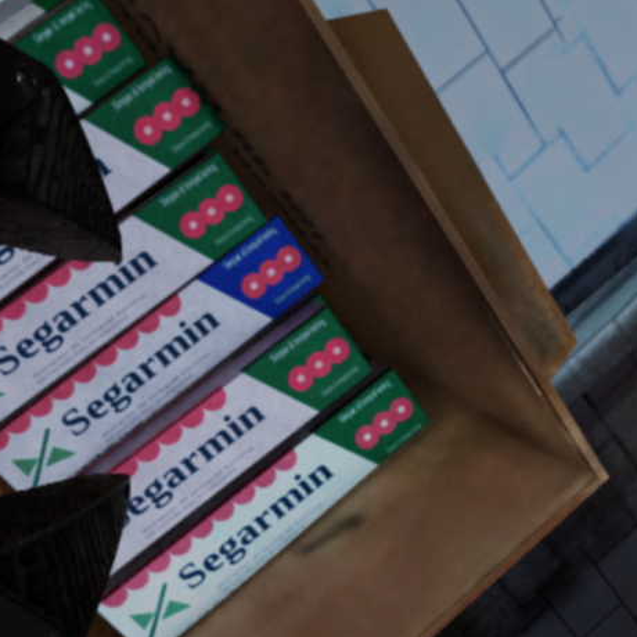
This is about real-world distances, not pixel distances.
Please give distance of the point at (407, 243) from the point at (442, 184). 0.040 m
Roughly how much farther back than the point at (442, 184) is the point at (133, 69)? 0.161 m
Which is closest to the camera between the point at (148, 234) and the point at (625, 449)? the point at (148, 234)
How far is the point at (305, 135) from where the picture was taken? 0.350 m
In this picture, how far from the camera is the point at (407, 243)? 0.337 m
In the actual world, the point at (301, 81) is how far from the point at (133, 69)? 0.178 m
